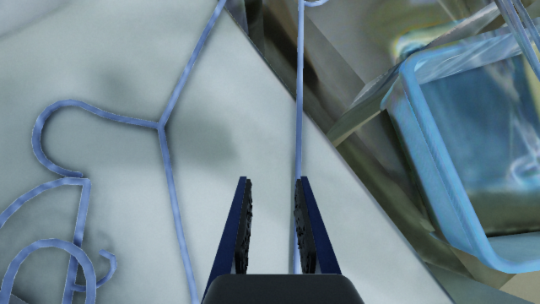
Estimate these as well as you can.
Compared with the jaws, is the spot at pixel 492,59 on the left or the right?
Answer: Hmm, right.
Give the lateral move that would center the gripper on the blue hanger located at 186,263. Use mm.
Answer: Just about 66 mm left.
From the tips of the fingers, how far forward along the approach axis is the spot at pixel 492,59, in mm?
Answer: The spot at pixel 492,59 is 204 mm ahead.
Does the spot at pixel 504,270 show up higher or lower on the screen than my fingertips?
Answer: The spot at pixel 504,270 is lower in the camera image.
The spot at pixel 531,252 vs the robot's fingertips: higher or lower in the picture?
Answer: In the picture, the spot at pixel 531,252 appears lower than the robot's fingertips.
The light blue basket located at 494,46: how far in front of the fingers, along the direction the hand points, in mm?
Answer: 173 mm along the approach axis.
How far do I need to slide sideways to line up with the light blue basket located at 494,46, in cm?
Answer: I'd say 24.3 cm right.
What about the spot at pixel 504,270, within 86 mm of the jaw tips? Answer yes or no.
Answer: No.
